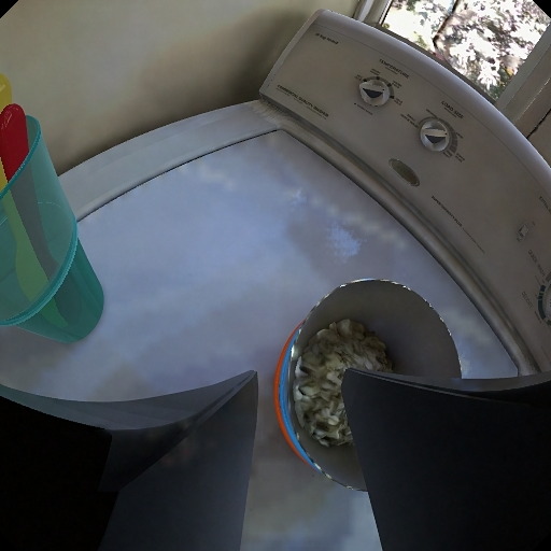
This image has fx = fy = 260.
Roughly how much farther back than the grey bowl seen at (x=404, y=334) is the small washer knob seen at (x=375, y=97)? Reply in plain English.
The small washer knob seen at (x=375, y=97) is farther by 8.9 cm.
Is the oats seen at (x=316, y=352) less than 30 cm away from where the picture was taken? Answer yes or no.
Yes
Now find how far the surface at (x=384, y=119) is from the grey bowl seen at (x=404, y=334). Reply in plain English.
About 26.4 cm, straight-line.
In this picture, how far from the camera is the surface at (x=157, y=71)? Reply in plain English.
Its depth is about 24.8 cm.
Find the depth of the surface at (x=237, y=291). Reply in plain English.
Approximately 20.6 cm.
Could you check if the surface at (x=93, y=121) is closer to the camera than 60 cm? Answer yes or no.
Yes
